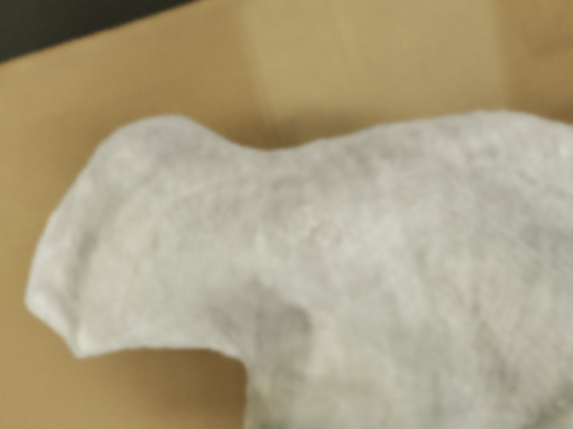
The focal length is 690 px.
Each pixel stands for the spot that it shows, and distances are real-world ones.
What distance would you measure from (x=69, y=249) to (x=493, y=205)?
95 mm

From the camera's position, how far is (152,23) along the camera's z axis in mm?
197

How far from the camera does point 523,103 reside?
0.196 metres

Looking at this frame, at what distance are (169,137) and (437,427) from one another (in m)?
0.085

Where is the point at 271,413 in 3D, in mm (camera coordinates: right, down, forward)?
(-3, 39, 132)

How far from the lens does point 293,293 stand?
0.132m

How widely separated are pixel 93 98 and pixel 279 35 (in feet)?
0.178

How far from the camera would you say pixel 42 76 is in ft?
0.662

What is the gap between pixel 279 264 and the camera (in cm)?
13.5

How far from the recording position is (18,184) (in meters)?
0.209

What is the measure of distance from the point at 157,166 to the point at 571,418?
10.0 cm

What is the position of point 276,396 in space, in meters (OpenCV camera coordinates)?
(-0.002, 0.035, 0.132)

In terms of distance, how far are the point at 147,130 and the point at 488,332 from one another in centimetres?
8.6

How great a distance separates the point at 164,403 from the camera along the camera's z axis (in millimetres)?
223

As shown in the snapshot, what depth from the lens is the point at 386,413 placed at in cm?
12.2

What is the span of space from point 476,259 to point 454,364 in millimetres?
21

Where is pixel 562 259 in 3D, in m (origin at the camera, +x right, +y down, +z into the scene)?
(0.055, 0.009, 0.132)

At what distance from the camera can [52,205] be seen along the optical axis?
0.210 metres
